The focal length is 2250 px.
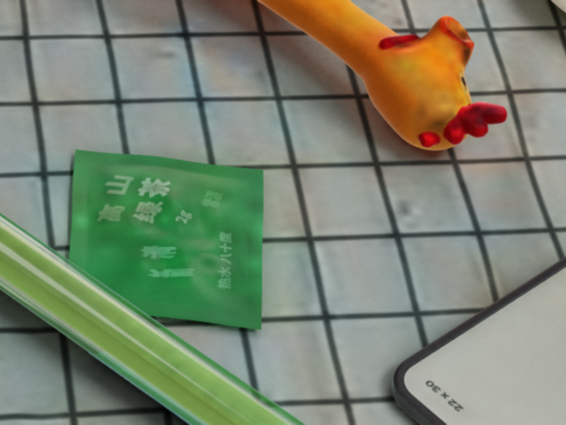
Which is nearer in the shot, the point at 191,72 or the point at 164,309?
the point at 164,309

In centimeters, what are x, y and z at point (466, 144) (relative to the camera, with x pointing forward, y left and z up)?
(104.6, -8.5, 3.2)

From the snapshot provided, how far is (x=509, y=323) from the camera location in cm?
95.6

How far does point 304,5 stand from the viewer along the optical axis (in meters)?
1.056

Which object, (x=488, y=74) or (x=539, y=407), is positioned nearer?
(x=539, y=407)

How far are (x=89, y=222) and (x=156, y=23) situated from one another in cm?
14.4

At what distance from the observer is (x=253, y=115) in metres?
1.045

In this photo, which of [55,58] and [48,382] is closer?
[48,382]

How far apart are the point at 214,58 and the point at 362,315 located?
17.5 cm

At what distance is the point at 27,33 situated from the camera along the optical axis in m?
1.070

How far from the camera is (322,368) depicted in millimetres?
936

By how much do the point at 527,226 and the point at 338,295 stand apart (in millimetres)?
101

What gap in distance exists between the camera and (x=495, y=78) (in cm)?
108.2

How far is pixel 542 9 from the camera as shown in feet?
3.689

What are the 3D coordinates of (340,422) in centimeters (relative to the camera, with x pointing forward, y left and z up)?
(91.6, -2.3, -8.5)

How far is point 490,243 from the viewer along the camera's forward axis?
1.000 metres

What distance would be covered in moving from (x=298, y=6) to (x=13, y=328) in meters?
0.225
